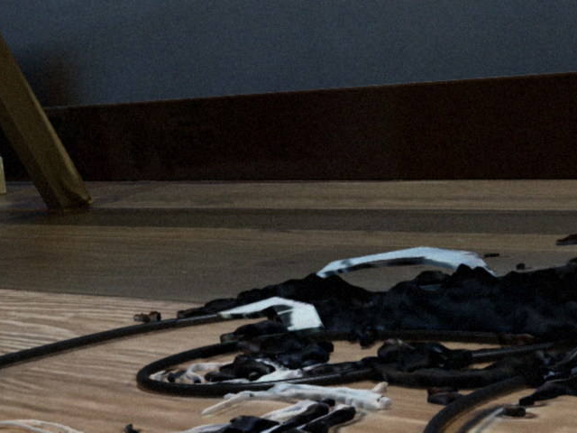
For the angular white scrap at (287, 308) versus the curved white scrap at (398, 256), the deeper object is the curved white scrap.
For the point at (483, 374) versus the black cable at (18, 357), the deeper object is the black cable at (18, 357).
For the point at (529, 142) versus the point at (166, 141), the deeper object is the point at (166, 141).
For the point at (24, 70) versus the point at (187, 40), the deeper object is the point at (24, 70).
